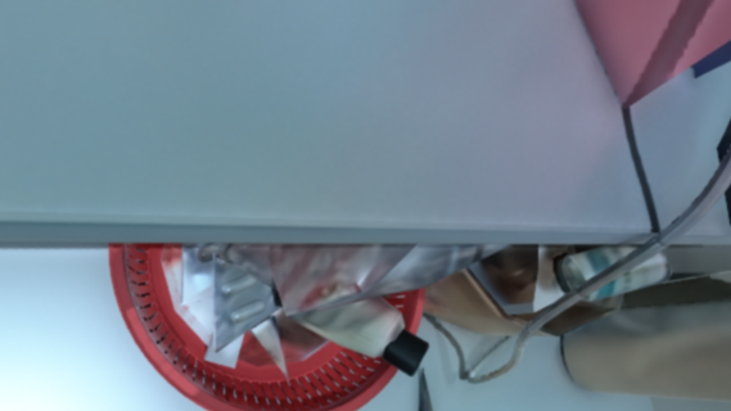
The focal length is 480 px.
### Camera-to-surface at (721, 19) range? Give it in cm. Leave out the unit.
15

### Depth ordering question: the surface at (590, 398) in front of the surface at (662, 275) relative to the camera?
Nope.

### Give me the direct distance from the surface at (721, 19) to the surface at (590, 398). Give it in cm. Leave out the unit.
34

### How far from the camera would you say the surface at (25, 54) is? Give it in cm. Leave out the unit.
8

